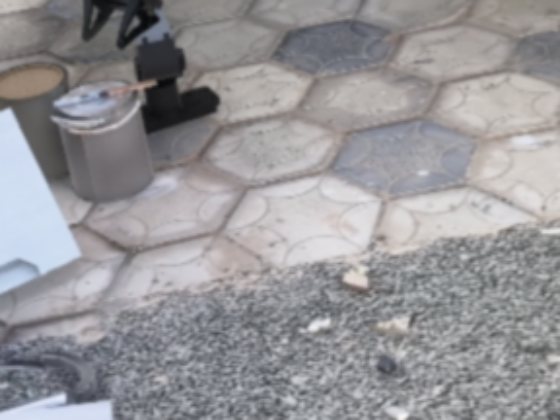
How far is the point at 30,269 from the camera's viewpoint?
6.696ft

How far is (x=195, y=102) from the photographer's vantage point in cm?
247.8

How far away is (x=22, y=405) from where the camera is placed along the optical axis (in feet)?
5.916

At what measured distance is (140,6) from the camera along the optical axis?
204.3cm

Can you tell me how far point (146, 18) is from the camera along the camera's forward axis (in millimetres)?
2069

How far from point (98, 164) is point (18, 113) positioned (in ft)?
0.568

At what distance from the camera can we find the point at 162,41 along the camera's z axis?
2.367 metres

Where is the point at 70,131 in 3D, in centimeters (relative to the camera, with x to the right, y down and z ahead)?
(-33.3, -12.5, 215.5)

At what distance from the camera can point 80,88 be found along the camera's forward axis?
7.444 feet

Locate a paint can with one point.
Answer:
[96, 162]

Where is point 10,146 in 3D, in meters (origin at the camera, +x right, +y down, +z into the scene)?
(-0.412, -0.097, 2.063)

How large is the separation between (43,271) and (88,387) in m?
0.282

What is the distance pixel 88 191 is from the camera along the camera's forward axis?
7.382 ft
